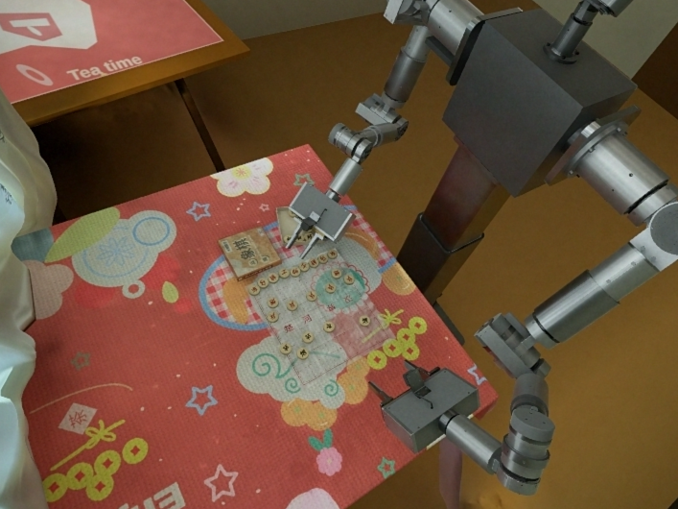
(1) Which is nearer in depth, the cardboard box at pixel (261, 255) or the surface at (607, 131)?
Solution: the surface at (607, 131)
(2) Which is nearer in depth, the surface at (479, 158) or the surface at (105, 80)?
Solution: the surface at (479, 158)
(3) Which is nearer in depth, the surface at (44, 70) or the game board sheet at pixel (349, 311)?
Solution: the game board sheet at pixel (349, 311)
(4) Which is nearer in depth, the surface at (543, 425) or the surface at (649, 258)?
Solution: the surface at (543, 425)
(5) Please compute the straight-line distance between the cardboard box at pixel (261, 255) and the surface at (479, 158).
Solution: about 58.9 cm
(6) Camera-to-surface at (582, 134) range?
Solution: about 82.2 cm
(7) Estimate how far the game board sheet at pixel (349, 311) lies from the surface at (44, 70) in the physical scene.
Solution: about 121.5 cm
